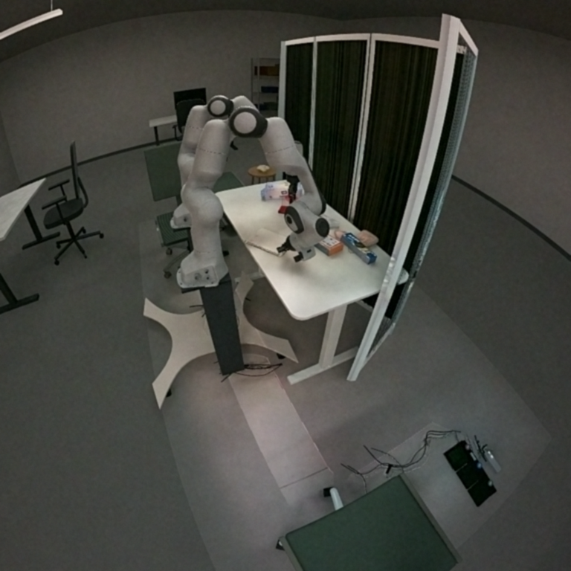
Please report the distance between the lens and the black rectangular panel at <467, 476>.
About 111.9cm.

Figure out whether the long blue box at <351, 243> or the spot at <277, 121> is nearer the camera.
The spot at <277, 121>.

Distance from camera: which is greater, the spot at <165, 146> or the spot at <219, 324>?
The spot at <165, 146>.

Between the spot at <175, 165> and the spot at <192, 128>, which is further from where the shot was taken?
The spot at <175, 165>.

